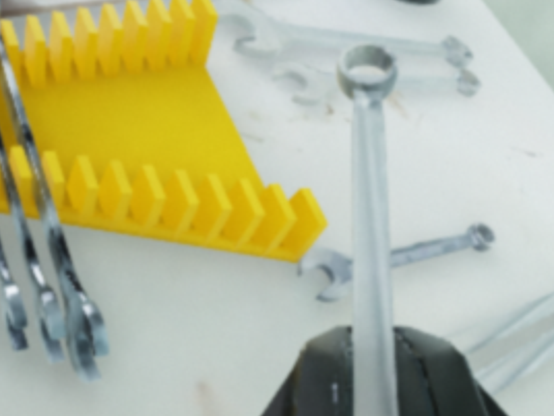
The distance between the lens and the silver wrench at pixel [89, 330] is 11.9 centimetres.
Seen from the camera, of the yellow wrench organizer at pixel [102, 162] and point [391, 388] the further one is the yellow wrench organizer at pixel [102, 162].
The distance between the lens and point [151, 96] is 19.9 centimetres.
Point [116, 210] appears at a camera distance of 15.0 centimetres.
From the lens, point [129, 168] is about 17.4 centimetres away.
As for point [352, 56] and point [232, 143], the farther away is point [232, 143].
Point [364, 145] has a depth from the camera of 13.0 centimetres.
